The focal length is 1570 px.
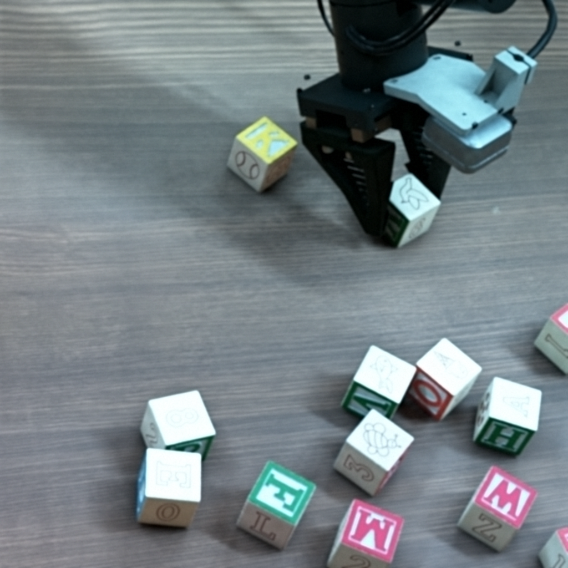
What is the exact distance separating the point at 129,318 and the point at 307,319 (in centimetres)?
11.3

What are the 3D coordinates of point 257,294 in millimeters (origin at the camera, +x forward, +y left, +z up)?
(984, 17, -6)

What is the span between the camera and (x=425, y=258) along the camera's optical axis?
1036 mm

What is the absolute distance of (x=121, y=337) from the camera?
94.0cm

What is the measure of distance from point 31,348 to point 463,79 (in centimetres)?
30.5

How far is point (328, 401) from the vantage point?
37.29 inches

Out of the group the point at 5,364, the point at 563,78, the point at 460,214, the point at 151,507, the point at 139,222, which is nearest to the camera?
the point at 151,507

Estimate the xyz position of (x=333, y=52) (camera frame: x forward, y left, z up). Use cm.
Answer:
(113.7, -3.6, 16.8)

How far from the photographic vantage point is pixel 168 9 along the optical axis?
112.4 cm

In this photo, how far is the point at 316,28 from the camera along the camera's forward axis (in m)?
1.148

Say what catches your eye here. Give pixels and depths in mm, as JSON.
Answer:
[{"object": "white block", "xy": [368, 460], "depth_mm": 892}, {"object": "green topped letter block", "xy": [276, 483], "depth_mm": 867}]

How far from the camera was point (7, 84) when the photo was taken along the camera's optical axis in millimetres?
1043

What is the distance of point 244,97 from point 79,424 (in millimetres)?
298

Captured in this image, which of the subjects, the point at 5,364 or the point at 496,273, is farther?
the point at 496,273

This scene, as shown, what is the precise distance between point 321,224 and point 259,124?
0.078m

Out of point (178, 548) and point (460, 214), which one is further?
point (460, 214)

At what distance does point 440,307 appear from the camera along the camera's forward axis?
101.3 cm

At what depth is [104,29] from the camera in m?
1.096
